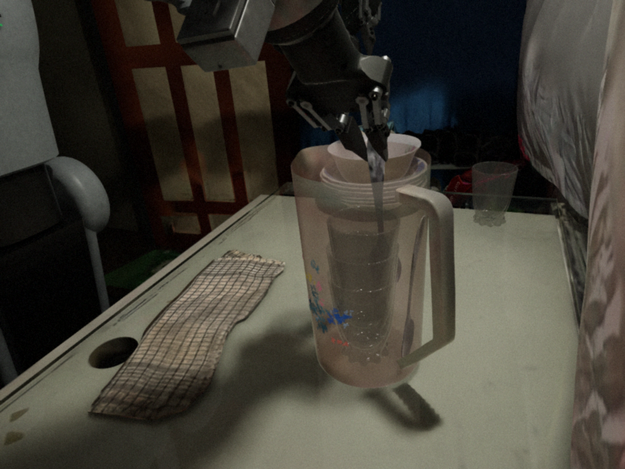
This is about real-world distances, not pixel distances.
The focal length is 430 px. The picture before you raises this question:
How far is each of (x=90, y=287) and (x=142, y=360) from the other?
0.954ft

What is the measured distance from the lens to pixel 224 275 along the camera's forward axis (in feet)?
2.283

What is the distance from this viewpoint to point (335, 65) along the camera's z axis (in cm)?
32.2

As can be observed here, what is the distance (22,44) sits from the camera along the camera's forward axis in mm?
557

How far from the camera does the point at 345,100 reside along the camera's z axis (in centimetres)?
36.2

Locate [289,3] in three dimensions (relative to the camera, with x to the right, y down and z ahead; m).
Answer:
(-0.014, -0.140, 0.263)

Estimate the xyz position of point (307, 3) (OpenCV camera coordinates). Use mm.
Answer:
(-3, -142, 267)

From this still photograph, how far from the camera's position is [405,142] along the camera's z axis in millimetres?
905

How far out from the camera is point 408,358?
43.0 centimetres

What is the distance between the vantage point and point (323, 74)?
1.067 feet

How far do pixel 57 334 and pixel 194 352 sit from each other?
0.329 metres

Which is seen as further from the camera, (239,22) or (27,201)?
(27,201)

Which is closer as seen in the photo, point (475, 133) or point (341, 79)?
point (341, 79)

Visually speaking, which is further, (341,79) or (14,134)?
(14,134)

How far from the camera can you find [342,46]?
317 millimetres

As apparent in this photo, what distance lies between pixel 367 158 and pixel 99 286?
1.896 ft

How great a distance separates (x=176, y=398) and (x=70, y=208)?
0.407 meters
